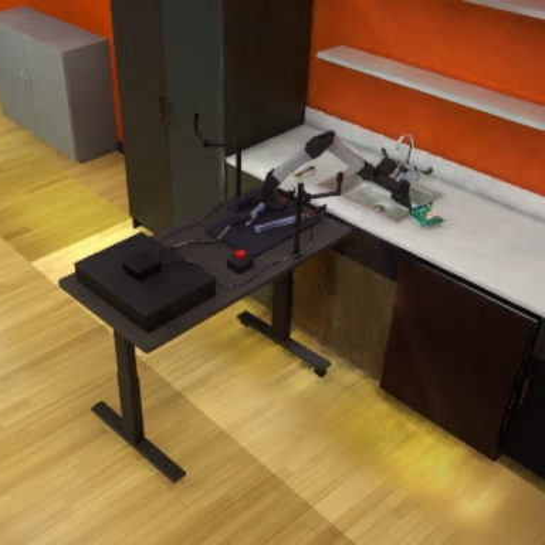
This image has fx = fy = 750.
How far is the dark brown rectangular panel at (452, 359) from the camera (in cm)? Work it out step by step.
Real size ≈ 60.4 cm
Opposite edges: (388, 327), (514, 390)
Apparent size = sqrt((514 - 388)^2 + (390 - 327)^2) = 141 px
Distance from the camera = focal length * real size / apparent size = 750 * 60.4 / 141 = 321.3 cm
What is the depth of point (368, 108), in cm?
388.4
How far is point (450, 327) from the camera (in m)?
3.156
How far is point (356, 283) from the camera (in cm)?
357.0
